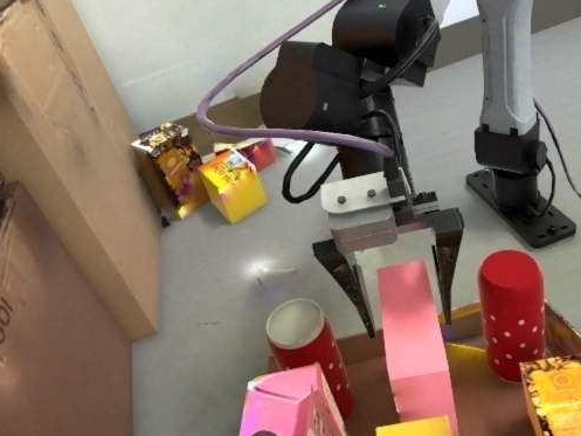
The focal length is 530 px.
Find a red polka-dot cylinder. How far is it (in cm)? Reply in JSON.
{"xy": [500, 288], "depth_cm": 45.5}
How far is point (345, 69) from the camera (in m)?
0.396
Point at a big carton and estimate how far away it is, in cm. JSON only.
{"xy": [22, 95], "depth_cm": 55.7}
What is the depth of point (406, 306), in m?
0.438
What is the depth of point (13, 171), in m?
0.566
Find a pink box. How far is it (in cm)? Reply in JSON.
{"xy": [413, 358], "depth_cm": 39.5}
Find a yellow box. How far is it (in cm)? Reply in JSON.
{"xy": [240, 189], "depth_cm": 91.2}
